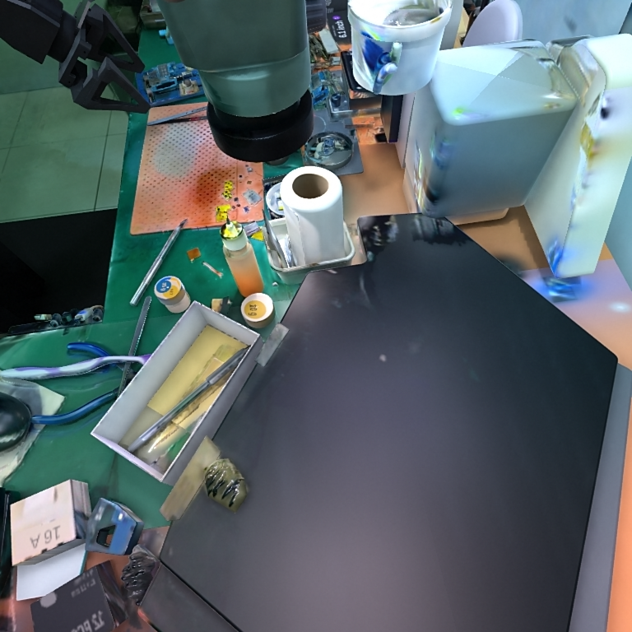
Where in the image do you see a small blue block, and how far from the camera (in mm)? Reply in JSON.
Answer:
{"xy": [115, 513], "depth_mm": 385}

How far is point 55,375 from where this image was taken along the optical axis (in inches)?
18.13

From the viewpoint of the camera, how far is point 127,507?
403 mm

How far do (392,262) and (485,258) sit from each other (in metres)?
0.100

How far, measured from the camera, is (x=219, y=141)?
365 millimetres

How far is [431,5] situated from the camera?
15.23 inches

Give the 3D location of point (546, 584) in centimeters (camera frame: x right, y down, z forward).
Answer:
(17.2, 20.1, 32.1)

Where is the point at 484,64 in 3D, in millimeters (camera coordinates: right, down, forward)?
(161, -240, 410)

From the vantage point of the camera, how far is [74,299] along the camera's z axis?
3.650ft

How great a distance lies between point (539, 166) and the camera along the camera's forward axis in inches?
17.25

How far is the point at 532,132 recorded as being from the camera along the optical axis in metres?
0.398

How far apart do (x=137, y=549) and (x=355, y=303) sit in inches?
11.81

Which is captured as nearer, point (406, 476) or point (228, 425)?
point (406, 476)

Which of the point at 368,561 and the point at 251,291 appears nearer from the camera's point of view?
the point at 368,561

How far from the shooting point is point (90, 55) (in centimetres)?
60.8

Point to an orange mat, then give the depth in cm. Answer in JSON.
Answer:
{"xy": [192, 176], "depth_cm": 60.1}

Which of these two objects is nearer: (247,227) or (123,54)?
(247,227)

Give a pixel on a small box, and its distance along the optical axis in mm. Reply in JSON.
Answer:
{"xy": [57, 519], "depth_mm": 371}

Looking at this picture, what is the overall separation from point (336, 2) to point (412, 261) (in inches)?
22.62

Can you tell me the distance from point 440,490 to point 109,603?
28.4cm
